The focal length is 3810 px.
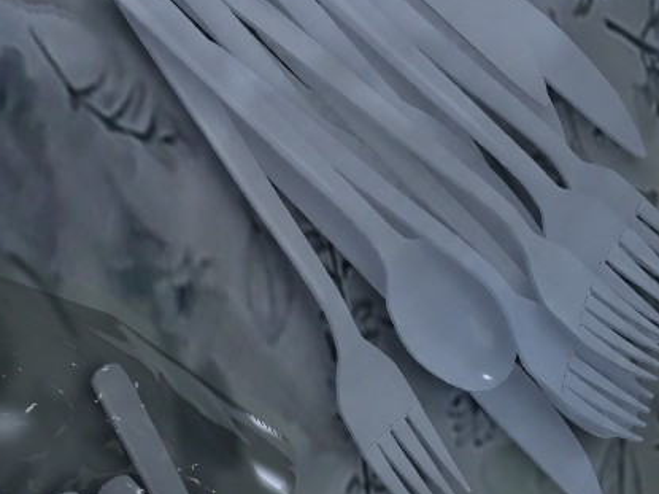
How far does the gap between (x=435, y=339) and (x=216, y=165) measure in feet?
0.255

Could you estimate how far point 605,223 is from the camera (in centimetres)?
103.3

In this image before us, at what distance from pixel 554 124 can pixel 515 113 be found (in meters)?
0.022

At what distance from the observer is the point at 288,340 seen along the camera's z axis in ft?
3.176

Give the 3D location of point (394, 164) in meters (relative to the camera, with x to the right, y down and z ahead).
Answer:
(0.017, -0.021, 0.990)

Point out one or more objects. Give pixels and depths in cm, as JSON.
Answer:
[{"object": "white spoon", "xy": [437, 286], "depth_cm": 99.4}, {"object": "white fork", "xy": [567, 305], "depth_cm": 101.5}, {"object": "white knife", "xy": [545, 450], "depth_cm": 101.4}]

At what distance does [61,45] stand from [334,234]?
9.1 centimetres

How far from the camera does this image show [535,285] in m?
1.005

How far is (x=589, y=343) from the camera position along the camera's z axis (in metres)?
1.012

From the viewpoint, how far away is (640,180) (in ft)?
3.464

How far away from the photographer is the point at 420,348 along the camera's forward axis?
0.986 m

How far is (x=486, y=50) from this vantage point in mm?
1020

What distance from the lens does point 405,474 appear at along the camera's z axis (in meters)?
0.979

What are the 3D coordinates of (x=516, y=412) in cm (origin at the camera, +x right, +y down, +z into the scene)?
(5.0, 4.4, 100.9)

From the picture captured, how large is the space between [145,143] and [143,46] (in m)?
0.025
